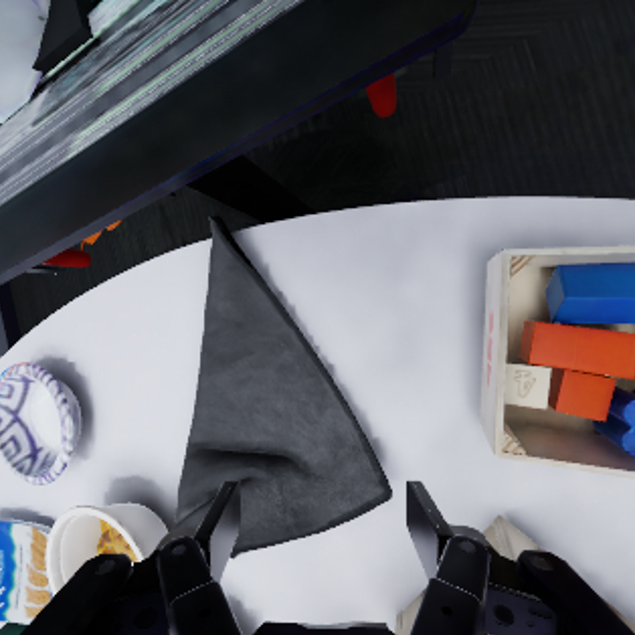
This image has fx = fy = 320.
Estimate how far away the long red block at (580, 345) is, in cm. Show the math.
Physical size ≈ 2.8 cm
Endpoints: (577, 369), (583, 327)
Size in the image = sqrt((583 - 577)^2 + (369 - 327)^2) = 42 px
Depth = focal length * physical size / size in the image = 320 * 2.8 / 42 = 21.3 cm
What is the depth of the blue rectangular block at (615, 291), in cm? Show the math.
Physical size ≈ 3.8 cm
Endpoints: (615, 262), (615, 323)
Size in the image = 323 - 262 = 61 px
Depth = focal length * physical size / size in the image = 320 * 3.8 / 61 = 19.9 cm
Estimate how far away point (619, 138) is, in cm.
80.3
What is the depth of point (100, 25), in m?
0.197
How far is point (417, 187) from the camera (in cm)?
96.2
